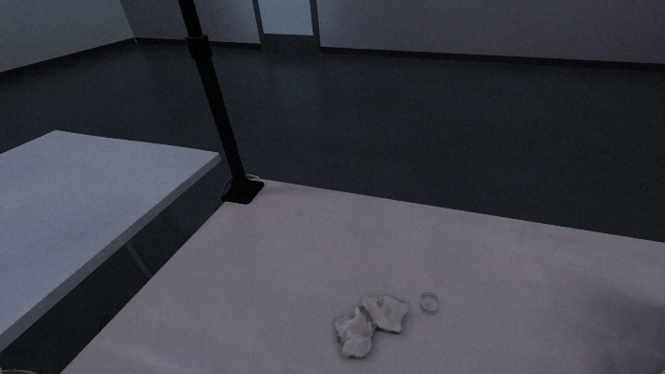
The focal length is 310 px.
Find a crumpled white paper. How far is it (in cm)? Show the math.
Position in the image: (367, 320)
Edges: (341, 342), (400, 301)
Size in the image = sqrt((400 - 341)**2 + (342 - 301)**2) = 72 px
Actual size ~ 9.8 cm
Distance from the camera = focal length * actual size / size in the image = 310 * 9.8 / 72 = 42.2 cm
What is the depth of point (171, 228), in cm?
107.3
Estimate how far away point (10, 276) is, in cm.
52.5
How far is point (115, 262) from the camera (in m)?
1.45
